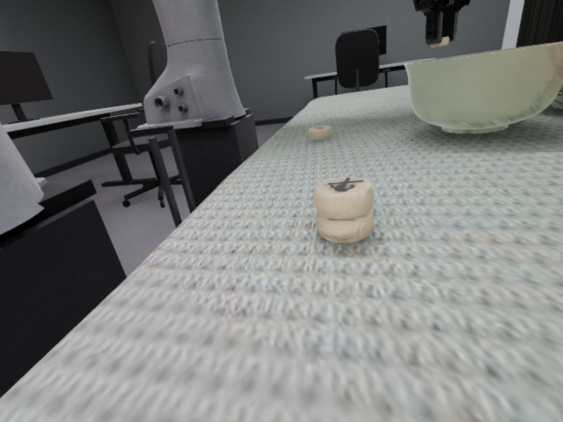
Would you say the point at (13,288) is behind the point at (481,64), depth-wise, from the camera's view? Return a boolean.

False

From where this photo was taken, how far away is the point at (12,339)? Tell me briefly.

About 18 centimeters from the camera.

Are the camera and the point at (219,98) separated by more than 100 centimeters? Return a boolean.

False

